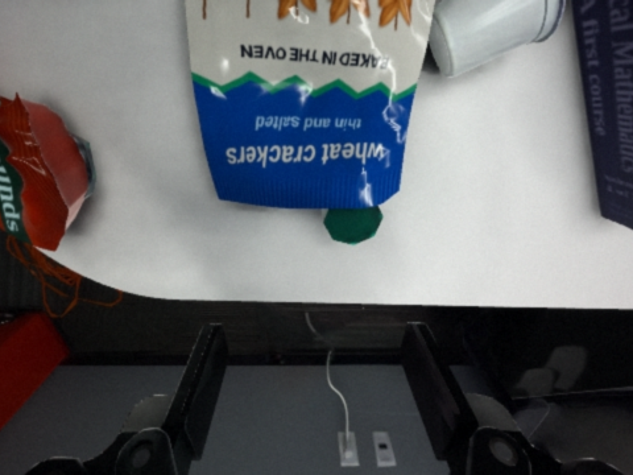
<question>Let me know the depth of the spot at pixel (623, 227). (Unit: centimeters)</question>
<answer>24.8</answer>
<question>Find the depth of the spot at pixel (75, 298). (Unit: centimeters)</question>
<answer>117.1</answer>
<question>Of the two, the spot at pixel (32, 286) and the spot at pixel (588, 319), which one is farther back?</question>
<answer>spot at pixel (32, 286)</answer>
